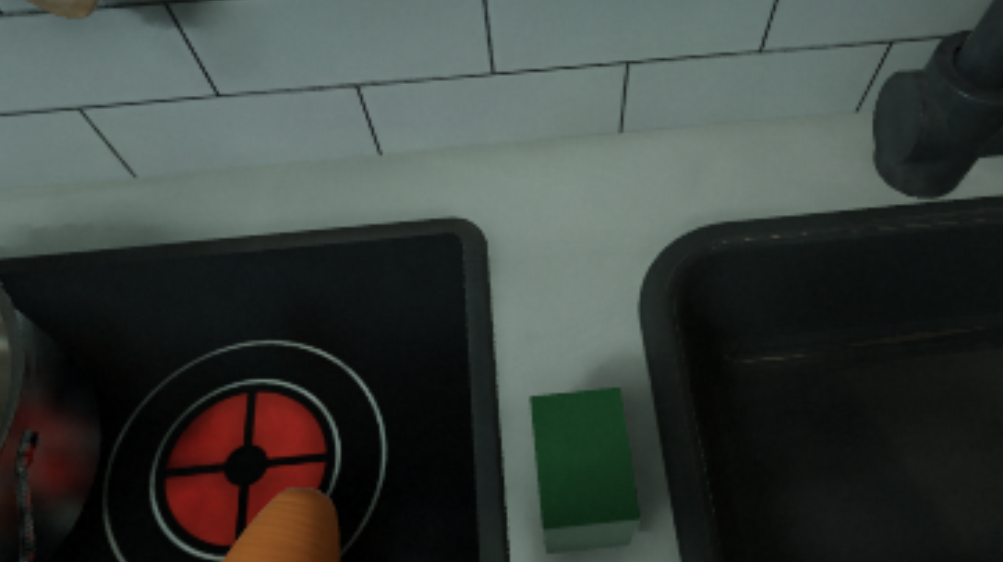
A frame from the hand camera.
Not the length, the width: how wide is the green block at (594, 419) in centimetres?
=> 2.6 centimetres.
Work out how long the green block at (594, 419) is. (Unit: centimetres)
=> 4.7 centimetres.
The green block at (594, 419) is how far from the camera in centimetres?
=> 19.5 centimetres.
Report the point-to-point distance between the carrot at (295, 544) and the green block at (594, 419). (Unit: centimetres)
=> 8.7 centimetres.
